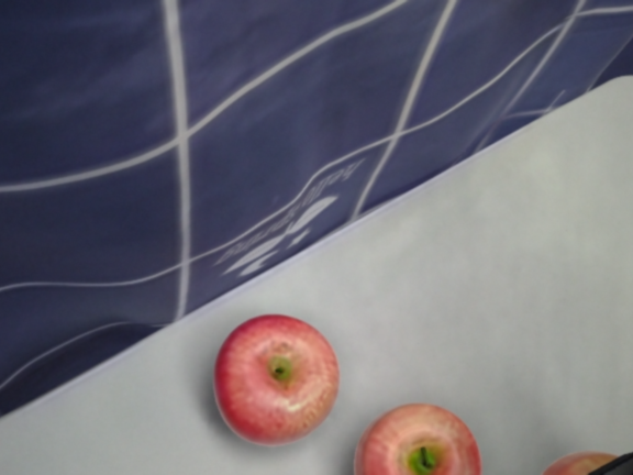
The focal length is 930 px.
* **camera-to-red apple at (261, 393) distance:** 55.7cm
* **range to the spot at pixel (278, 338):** 57.1cm
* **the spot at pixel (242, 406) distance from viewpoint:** 55.6cm
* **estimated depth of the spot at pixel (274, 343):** 57.1cm
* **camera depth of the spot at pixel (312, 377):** 56.4cm
